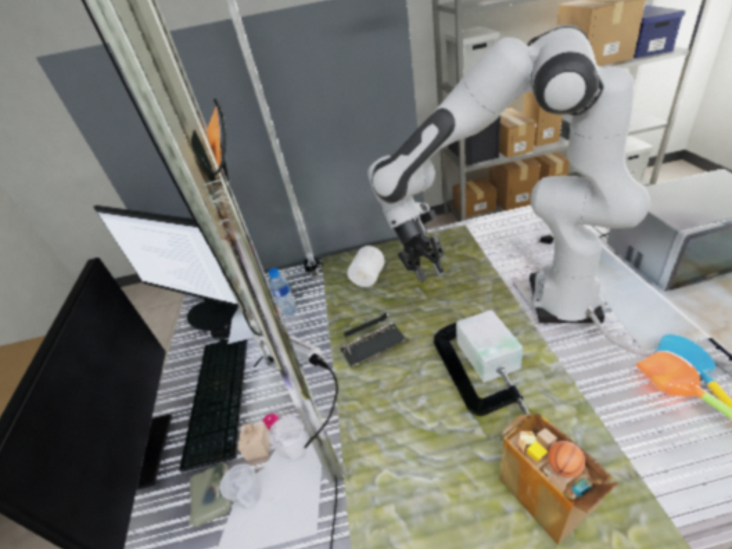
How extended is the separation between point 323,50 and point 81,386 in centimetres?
106.5

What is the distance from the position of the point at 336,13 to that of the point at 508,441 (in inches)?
46.87

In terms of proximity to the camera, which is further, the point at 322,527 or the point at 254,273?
the point at 322,527

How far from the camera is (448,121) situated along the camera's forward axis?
2.779ft

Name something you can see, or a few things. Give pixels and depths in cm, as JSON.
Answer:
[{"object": "white toilet paper roll", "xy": [369, 261], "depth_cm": 140.3}, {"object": "clear cup", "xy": [244, 484], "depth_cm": 94.0}, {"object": "black keyboard", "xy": [226, 380], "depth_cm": 119.2}, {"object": "cardboard box", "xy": [552, 512], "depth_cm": 72.5}, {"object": "microwave oven", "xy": [692, 229], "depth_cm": 119.7}, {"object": "computer monitor", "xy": [103, 397], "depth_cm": 89.8}]

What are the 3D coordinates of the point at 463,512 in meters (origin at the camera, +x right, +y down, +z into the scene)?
(0.200, 0.486, 0.815)

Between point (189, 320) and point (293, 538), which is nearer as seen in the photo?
point (293, 538)

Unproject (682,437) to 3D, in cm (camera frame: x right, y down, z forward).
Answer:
(68.8, 35.4, 85.4)

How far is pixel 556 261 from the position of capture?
107.0cm

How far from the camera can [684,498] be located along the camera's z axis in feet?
2.506

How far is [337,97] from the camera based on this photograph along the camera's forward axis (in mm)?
1312

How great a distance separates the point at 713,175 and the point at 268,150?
1.543m

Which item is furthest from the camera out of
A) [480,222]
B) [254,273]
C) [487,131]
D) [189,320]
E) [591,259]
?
[487,131]

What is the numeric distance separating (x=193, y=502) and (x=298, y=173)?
1.012 m

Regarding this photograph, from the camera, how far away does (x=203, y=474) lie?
96.0 cm

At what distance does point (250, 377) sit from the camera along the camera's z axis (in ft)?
3.962

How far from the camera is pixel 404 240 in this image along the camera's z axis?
1.097 m

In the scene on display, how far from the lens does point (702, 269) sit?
4.172ft
